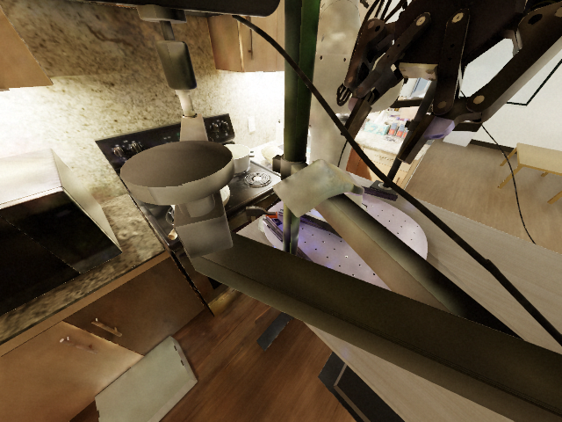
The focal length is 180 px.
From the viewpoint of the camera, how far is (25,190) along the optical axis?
559 millimetres

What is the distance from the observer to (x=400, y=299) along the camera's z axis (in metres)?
0.074

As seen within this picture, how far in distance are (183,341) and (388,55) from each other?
5.592ft

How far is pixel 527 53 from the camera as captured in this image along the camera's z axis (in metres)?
0.108

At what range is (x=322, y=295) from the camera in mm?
74

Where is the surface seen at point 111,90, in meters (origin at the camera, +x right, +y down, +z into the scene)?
(-0.831, -0.586, 0.880)

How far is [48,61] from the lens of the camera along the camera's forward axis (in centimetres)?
72.3

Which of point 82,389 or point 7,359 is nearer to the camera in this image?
point 7,359

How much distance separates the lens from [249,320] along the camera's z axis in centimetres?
136.0

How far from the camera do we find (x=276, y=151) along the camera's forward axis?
1.388 metres

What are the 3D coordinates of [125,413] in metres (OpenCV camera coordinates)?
(-0.789, 1.025, 0.911)

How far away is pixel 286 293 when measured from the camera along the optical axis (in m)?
0.075

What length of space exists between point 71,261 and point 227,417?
1122 millimetres

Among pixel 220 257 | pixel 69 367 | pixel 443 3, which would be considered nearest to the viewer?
pixel 220 257

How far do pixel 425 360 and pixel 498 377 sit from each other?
0.063ft

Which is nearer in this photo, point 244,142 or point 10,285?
point 10,285

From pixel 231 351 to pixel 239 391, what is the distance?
21.2cm
